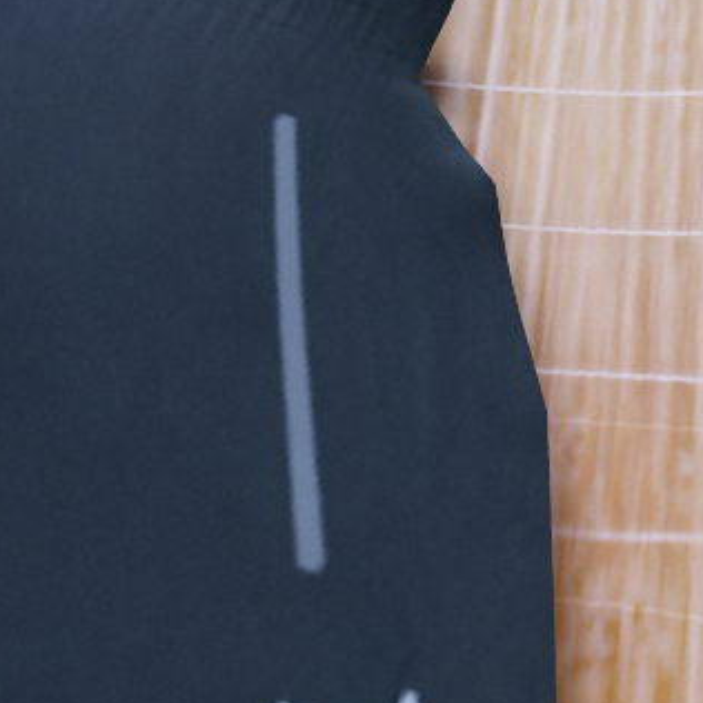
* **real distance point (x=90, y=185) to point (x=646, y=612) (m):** 0.210
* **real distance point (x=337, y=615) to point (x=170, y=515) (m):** 0.054
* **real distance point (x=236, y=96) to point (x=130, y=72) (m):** 0.038
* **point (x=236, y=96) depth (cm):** 29.4
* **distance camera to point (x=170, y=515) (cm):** 23.0
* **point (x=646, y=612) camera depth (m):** 0.204
